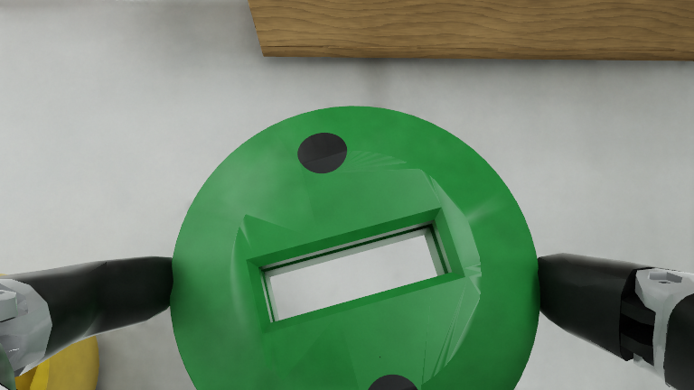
Tell me the distance from the camera to the green lid located at (322,162). Measure in centimeters. Number only.
9.0

I want to know how far the surface at (545,151) is from the green lid located at (322,162). Measure in centimeters. Number only.
13.9

Work out how far the surface at (42,195) is from the camera's viewpoint. Measure in centimeters. Number only.
19.5

quick q: the surface at (44,9) farther from cam than the surface at (224,195)? Write 1 for yes and 0 for no.
1

Any idea how far the surface at (248,304) is from the surface at (683,124), in centimeters? Number only.
20.0

does the surface at (400,387) sit closer to the lens than the surface at (683,124) does
Write 1 for yes and 0 for no.
1

